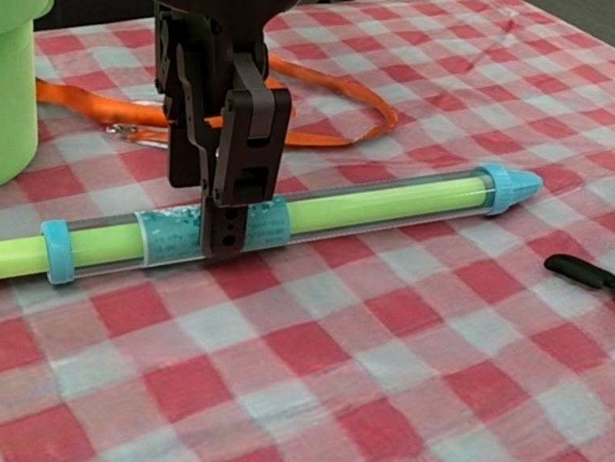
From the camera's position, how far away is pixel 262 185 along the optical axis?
34.6 cm

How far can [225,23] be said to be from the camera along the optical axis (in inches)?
12.51

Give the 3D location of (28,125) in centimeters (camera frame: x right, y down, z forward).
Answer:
(-15.9, -6.0, 45.2)

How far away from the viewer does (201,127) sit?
1.143ft

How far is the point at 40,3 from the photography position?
412 millimetres

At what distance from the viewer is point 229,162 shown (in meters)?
0.325

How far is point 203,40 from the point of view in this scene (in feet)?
1.113

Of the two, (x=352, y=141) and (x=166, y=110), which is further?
(x=352, y=141)

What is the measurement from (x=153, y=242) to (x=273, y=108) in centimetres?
11.1

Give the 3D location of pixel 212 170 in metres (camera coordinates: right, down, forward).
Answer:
(-0.043, -0.027, 0.354)

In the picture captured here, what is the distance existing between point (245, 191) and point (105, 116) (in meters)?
0.199

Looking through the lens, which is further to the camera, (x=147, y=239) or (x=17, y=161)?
(x=17, y=161)

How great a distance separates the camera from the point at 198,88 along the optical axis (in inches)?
13.56

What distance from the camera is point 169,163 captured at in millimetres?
426

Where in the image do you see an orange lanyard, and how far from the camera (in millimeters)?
(142, 130), 507 millimeters

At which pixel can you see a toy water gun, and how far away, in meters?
[103,237], 0.378 meters

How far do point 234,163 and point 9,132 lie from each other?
17.3 cm

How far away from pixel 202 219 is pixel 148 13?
0.454 m
